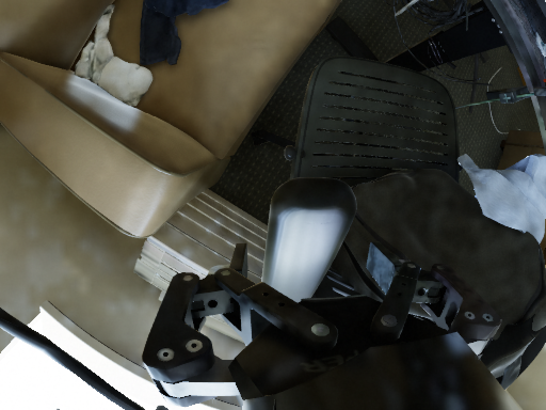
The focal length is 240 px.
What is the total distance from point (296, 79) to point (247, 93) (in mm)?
491

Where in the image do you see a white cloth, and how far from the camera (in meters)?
(99, 73), 0.396 meters

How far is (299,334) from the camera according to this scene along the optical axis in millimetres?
68

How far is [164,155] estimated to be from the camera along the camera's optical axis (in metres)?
0.277

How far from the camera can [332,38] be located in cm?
80.9

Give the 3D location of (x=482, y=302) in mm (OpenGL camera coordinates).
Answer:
(96, -45, -72)

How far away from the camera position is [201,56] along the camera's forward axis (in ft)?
1.323

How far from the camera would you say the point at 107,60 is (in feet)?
1.273

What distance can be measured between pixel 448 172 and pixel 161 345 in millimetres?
670

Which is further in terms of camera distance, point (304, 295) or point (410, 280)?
point (304, 295)

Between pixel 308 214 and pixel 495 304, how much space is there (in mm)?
387

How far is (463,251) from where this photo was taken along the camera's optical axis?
1.060ft

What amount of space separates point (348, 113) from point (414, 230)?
0.892 ft

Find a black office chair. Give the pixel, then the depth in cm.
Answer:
(305, 209), 11.6 cm

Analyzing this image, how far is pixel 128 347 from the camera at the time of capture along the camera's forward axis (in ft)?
0.871

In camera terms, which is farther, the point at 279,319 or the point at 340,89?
the point at 340,89

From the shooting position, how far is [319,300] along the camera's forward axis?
9.5cm

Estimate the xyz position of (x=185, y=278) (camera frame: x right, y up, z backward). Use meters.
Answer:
(-0.042, -0.035, -0.104)

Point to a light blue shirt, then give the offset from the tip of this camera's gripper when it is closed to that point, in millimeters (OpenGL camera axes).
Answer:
[526, 205], offset (462, 31, -96)

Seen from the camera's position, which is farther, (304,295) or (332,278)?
(332,278)
